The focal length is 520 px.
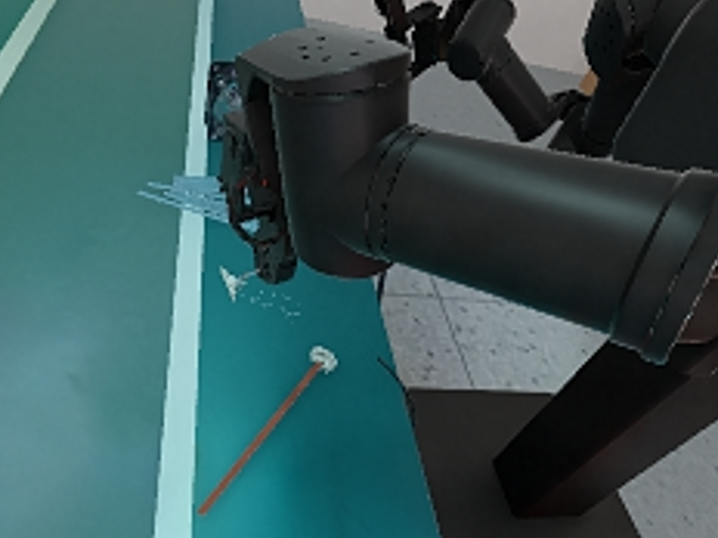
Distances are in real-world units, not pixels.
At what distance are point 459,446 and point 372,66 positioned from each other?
111.5 centimetres

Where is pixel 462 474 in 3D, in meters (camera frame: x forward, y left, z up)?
(1.171, -0.236, -0.476)

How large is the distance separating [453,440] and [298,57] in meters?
1.11

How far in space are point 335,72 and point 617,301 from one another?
0.16m

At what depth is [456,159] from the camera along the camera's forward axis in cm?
27.5

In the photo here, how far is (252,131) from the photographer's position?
1.152ft

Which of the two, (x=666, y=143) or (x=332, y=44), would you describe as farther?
(x=666, y=143)

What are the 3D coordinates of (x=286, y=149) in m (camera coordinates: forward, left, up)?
(0.305, 0.042, 0.063)

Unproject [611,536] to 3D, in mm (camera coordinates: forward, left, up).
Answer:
(1156, -563, -605)

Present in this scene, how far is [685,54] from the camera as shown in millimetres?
647

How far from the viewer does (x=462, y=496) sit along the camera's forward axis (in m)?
1.13

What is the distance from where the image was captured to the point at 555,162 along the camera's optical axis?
10.23 inches

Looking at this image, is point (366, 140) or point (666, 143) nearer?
point (366, 140)

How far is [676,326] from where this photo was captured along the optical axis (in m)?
0.22

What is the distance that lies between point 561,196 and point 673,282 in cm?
5.7

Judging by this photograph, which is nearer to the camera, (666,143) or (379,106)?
(379,106)

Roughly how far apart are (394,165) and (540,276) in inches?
3.63

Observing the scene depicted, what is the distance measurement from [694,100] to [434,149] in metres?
0.47

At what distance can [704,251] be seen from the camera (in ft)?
0.70

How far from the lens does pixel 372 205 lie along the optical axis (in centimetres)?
29.0

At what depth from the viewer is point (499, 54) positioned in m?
0.98
